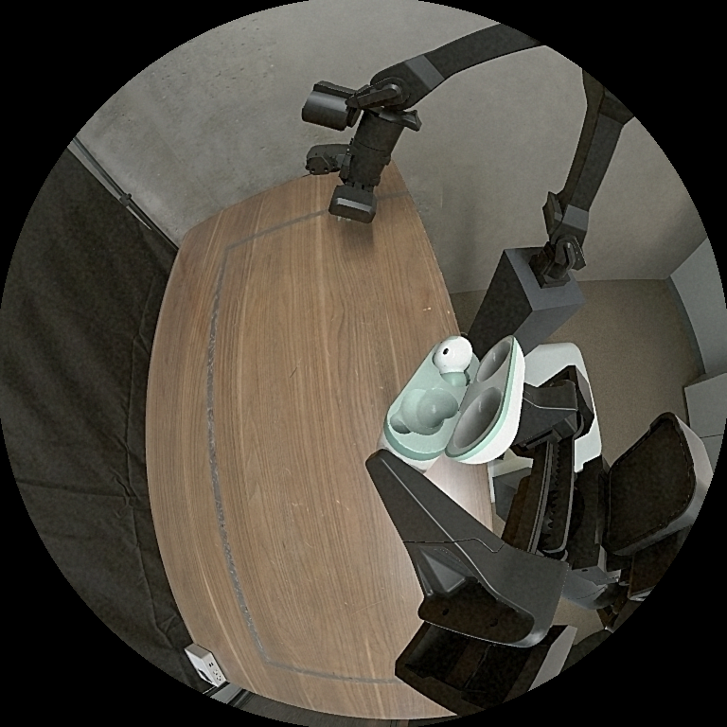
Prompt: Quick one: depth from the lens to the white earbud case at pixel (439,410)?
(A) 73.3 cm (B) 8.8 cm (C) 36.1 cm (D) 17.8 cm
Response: B

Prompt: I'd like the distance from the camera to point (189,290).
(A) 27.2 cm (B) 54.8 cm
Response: B

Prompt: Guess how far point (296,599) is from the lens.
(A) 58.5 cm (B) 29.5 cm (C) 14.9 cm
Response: B

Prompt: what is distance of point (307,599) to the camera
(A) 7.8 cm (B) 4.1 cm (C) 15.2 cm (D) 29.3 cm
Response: D

